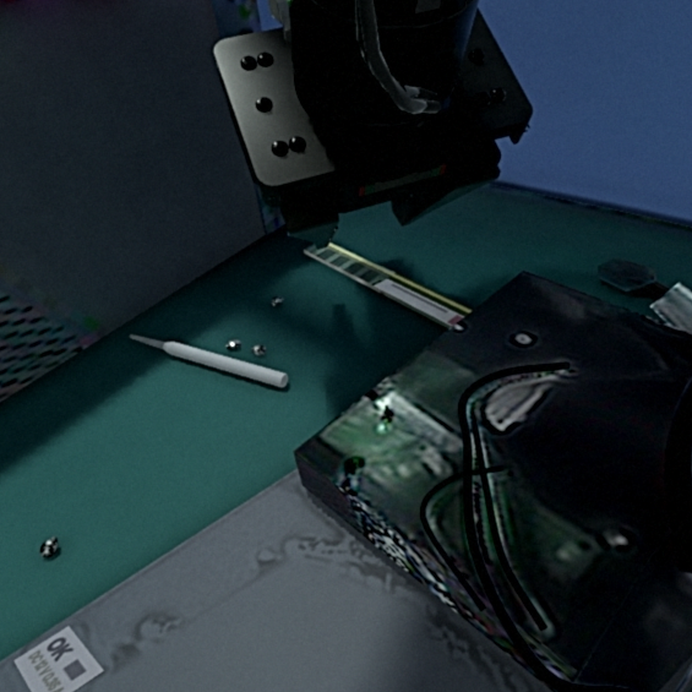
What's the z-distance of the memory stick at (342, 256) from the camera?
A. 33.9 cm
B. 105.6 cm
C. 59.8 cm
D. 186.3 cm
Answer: A. 33.9 cm
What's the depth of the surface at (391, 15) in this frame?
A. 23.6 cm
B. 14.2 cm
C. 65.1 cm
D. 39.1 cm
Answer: B. 14.2 cm
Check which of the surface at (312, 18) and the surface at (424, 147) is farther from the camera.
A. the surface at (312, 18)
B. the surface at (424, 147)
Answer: B. the surface at (424, 147)
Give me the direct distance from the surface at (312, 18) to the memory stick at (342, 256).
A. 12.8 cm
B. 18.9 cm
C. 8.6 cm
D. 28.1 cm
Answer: B. 18.9 cm
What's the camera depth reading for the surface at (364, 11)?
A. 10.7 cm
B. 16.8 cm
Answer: A. 10.7 cm
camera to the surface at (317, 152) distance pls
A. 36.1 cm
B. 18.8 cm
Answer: B. 18.8 cm
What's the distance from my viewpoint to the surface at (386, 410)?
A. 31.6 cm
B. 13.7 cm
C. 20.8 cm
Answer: C. 20.8 cm
